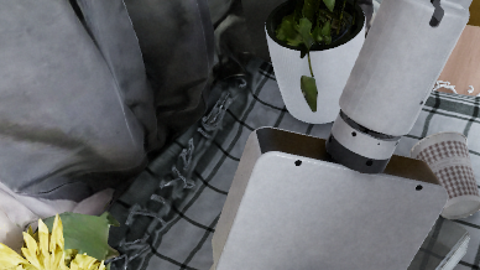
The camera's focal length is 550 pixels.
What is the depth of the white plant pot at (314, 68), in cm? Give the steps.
Actual span ~ 14.0 cm
Edges: (268, 16), (365, 22)
Apparent span = sqrt((365 - 268)**2 + (22 - 16)**2) = 97 px
Distance = focal length * actual span / apparent span = 550 * 14.0 / 97 = 79.4 cm
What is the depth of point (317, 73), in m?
0.761
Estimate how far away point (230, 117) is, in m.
0.881
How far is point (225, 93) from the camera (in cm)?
89.8
